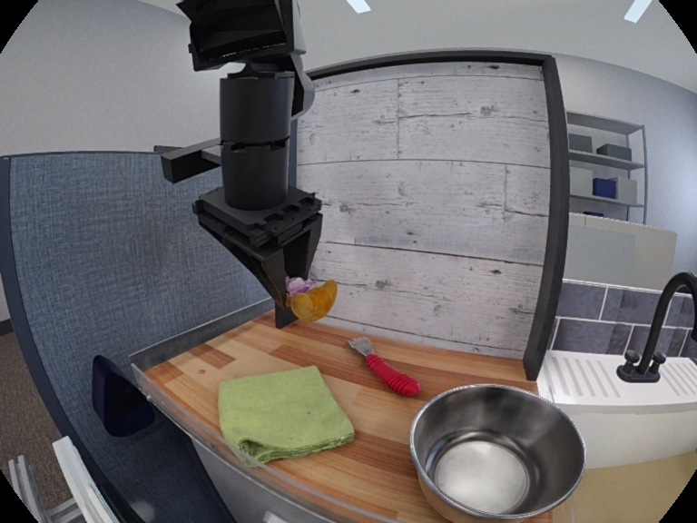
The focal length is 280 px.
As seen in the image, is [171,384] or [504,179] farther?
[504,179]

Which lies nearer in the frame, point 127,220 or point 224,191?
point 224,191

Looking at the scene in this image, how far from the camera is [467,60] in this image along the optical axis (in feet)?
0.794

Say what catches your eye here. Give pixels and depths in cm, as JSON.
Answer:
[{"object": "fork", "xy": [390, 379], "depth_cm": 25.5}, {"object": "green folded cloth", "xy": [269, 421], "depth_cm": 18.9}, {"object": "steel pan", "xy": [500, 479], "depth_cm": 13.1}, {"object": "lumpy orange-brown toy", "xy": [312, 300], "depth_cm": 26.3}]

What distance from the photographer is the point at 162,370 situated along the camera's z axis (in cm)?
24.9

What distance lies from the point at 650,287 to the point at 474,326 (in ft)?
3.178

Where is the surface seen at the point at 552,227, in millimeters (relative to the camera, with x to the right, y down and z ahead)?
(213, -36, 237)

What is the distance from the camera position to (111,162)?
0.218 m

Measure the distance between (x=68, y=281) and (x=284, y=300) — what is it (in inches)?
9.38

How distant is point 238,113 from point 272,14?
0.073m

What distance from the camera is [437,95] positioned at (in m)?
0.271

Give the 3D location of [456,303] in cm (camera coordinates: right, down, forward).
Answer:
(12.7, 5.0, 31.1)

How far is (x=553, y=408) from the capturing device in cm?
14.4

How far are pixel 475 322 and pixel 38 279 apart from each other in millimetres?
481

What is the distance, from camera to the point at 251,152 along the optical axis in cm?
18.2

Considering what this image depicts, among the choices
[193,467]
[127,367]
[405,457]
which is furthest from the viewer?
[193,467]

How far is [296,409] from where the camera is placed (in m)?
0.207

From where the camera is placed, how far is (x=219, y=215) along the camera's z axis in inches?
8.42
